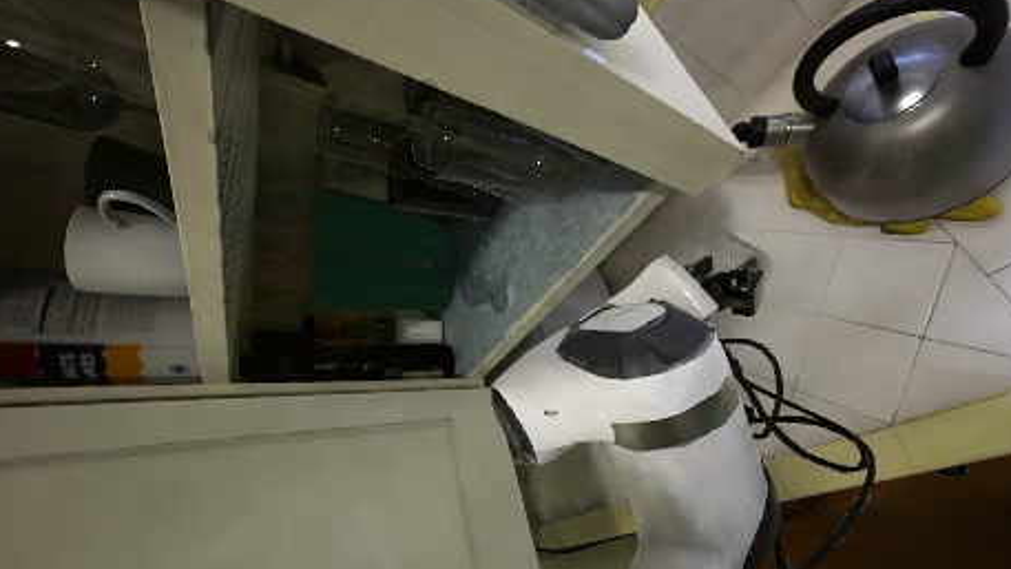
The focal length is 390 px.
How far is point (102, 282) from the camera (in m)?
0.364
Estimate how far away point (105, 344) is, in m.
0.401
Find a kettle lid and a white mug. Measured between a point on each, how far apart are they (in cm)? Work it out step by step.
Kettle lid: pixel (870, 91), depth ≈ 38.5 cm
White mug: pixel (129, 266), depth ≈ 36.7 cm
Gap in the image plane ≈ 73.0 cm
Depth gap = 38.5 - 36.7 = 1.8 cm
Straight-line distance = √(gap in the image plane² + depth gap²) = √(73.0² + 1.8²) = 73.0 cm
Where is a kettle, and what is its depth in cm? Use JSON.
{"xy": [981, 56], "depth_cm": 33.2}
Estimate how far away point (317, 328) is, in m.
0.760
